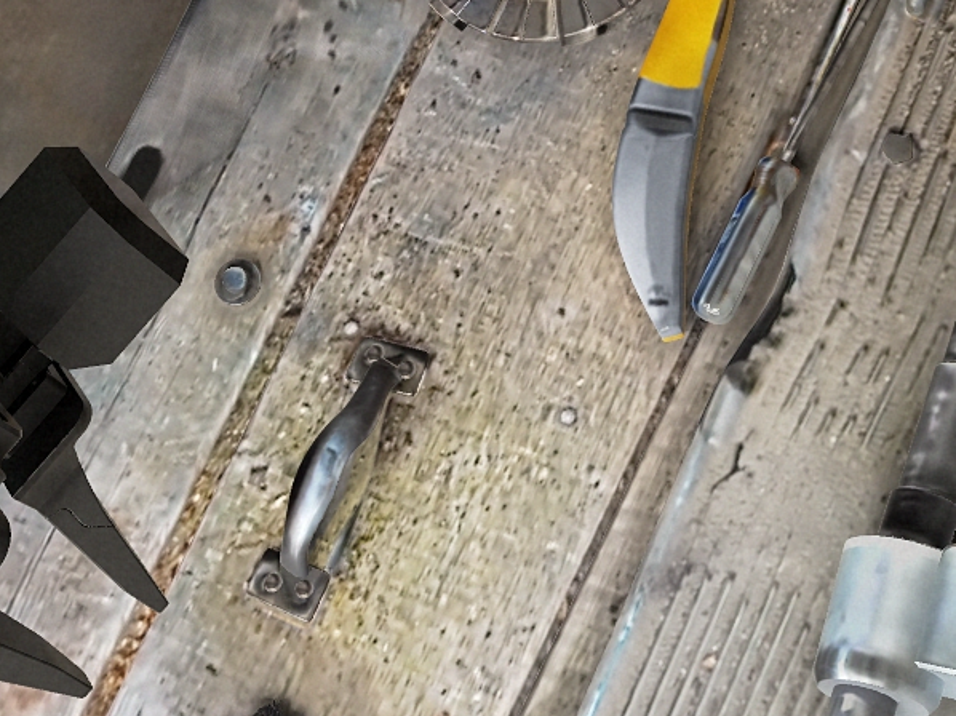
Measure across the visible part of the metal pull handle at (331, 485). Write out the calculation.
Actual size ~ 9.8 cm
Opposite edges: (275, 608), (397, 343)
Size in the image = sqrt((397 - 275)**2 + (608 - 343)**2) = 292 px
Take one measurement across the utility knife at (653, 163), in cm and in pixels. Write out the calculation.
Actual size ~ 2.6 cm
Opposite edges: (615, 158), (695, 170)
Size in the image = sqrt((695 - 615)**2 + (170 - 158)**2) = 81 px
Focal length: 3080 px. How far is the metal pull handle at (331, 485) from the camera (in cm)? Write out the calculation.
Distance = focal length * actual size / size in the image = 3080 * 9.8 / 292 = 103.4 cm
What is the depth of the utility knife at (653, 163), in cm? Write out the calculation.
Distance = focal length * actual size / size in the image = 3080 * 2.6 / 81 = 98.9 cm
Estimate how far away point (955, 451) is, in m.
0.941
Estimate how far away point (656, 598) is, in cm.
98.5
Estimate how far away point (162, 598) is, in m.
0.811
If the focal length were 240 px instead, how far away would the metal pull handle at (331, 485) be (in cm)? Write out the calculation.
Distance = focal length * actual size / size in the image = 240 * 9.8 / 292 = 8.1 cm
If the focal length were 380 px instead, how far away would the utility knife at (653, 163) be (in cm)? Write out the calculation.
Distance = focal length * actual size / size in the image = 380 * 2.6 / 81 = 12.2 cm
